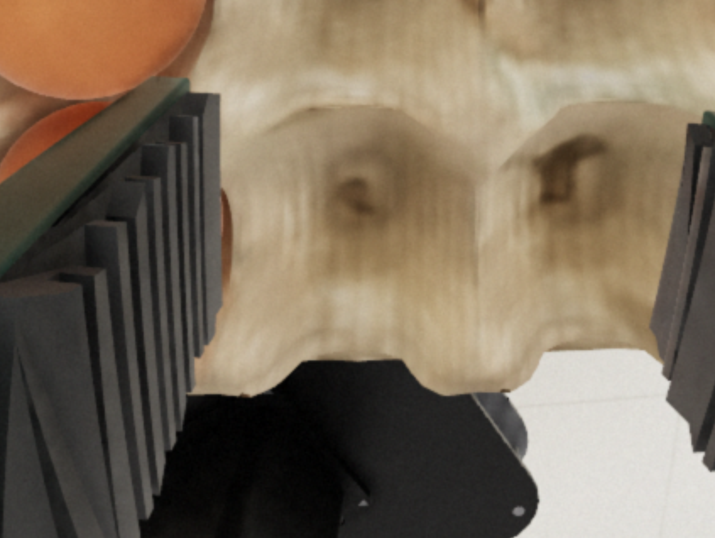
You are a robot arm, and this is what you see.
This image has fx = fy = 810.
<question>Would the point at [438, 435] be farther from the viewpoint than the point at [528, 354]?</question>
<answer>yep</answer>
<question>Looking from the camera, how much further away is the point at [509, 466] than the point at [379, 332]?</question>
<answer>619 mm</answer>
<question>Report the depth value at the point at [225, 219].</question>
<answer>168 mm</answer>
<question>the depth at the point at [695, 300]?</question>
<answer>67 mm</answer>
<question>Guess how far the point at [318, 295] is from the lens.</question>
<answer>176 mm</answer>
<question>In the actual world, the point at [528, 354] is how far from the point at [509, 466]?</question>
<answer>669 mm</answer>
